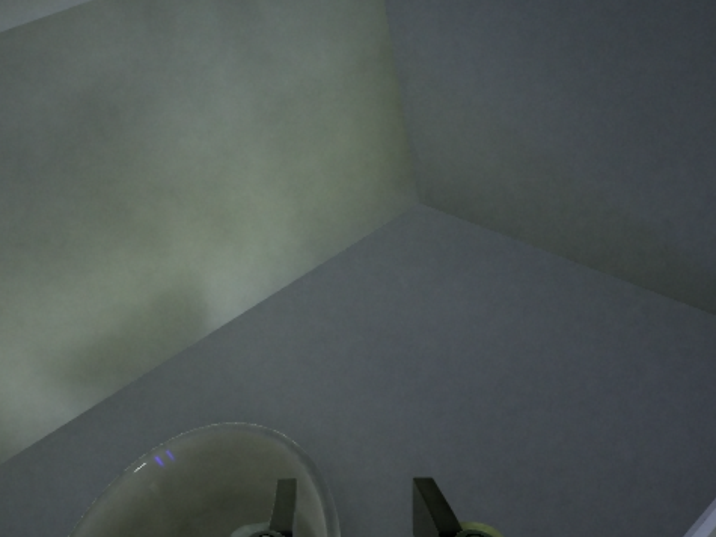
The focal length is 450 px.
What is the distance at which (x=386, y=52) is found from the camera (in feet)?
1.262

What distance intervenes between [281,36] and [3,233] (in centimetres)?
23.1

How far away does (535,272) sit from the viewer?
356mm

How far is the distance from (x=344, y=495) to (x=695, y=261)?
0.797 feet

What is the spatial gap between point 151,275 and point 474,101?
10.91 inches

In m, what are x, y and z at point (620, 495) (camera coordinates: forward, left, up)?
(0.224, -0.121, -0.106)

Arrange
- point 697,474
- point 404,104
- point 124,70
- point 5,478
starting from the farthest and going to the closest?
point 404,104, point 5,478, point 124,70, point 697,474

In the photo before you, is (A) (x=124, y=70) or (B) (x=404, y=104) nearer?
(A) (x=124, y=70)

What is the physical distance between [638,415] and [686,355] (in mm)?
53

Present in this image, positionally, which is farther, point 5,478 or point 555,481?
point 5,478

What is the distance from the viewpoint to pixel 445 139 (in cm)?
39.5

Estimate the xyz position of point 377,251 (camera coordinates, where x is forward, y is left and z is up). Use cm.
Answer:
(42.5, -1.7, 1.6)

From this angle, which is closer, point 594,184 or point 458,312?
point 594,184

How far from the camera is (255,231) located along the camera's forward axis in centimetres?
37.3

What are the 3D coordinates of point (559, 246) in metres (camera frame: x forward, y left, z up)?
(0.359, -0.151, 0.017)

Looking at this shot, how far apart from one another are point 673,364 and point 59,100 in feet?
1.279

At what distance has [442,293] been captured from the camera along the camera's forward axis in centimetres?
36.0

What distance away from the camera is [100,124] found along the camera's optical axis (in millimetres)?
276

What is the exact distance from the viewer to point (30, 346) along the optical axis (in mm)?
299

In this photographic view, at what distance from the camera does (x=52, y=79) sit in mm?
253

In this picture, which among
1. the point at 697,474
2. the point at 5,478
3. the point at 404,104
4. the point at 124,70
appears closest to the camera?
the point at 697,474

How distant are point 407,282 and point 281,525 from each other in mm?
266

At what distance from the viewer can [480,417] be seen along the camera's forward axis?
0.886ft
